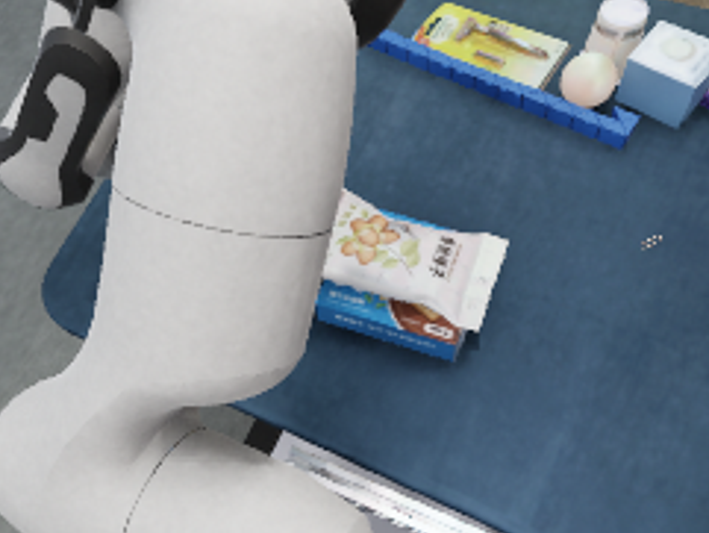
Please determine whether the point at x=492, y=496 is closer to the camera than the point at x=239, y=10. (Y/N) N
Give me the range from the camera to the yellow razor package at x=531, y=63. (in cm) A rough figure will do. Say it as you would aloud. one hundred three centimetres
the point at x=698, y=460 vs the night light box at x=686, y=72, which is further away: the night light box at x=686, y=72
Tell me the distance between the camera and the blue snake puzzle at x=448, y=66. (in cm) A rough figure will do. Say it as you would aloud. one hundred one centimetres
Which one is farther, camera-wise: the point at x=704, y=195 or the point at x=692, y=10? the point at x=692, y=10
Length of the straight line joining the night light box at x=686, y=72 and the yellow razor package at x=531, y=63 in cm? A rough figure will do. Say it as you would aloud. nineteen centimetres
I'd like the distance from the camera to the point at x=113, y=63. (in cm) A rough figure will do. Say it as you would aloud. fifty-four centimetres
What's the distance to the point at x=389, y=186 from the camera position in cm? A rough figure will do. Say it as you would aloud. ninety-five centimetres
